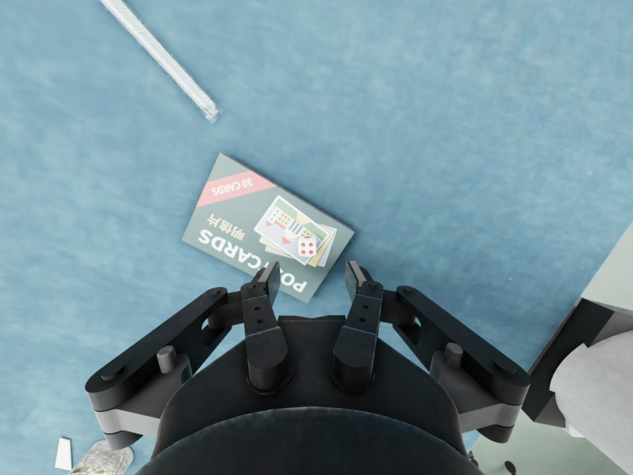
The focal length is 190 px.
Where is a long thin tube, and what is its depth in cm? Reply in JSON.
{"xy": [119, 13], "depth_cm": 15.4}
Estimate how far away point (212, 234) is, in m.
0.190
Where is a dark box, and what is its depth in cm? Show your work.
Position in the image: (268, 228)
Opposite edges: (200, 195), (334, 262)
Apparent size = √((334 − 200)² + (262 − 195)²) = 150 px
Actual size ≈ 14.4 cm
Depth = focal length × actual size ÷ apparent size = 190 × 14.4 ÷ 150 = 18.2 cm
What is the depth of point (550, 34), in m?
0.166
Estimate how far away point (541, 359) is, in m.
0.256
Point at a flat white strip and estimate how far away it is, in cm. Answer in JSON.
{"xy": [62, 449], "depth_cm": 28.3}
